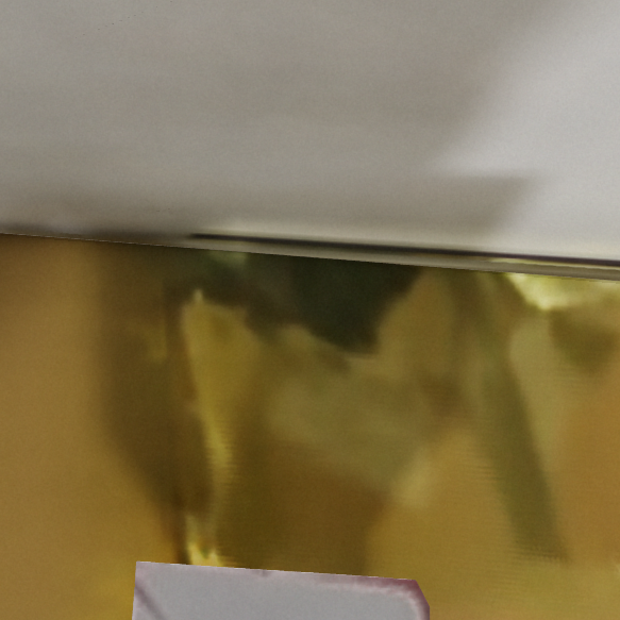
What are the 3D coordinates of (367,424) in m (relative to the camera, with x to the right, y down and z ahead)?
(0.016, 0.033, 0.216)

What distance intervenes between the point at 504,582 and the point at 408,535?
30 millimetres

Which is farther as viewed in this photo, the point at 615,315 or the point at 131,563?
the point at 615,315

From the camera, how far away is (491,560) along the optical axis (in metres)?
0.21

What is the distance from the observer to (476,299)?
0.740 ft

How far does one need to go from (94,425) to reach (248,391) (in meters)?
0.04

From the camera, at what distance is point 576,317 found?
8.94 inches

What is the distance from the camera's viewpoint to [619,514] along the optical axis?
0.22m

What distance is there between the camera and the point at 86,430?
0.683 ft

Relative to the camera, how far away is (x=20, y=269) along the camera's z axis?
21.6 centimetres

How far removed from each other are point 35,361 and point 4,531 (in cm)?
4.9

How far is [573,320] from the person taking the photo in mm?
227

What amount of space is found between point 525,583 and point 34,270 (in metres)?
0.17

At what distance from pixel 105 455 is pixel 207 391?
0.03 meters

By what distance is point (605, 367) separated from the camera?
225mm

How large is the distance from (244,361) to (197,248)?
36 mm

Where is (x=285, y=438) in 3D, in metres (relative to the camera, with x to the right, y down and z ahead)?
(-0.007, 0.037, 0.213)

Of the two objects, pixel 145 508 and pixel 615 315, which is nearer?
pixel 145 508

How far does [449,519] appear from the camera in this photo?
0.21 meters

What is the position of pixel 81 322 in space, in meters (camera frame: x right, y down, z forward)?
(-0.065, 0.004, 0.214)

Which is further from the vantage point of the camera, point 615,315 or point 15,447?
point 615,315
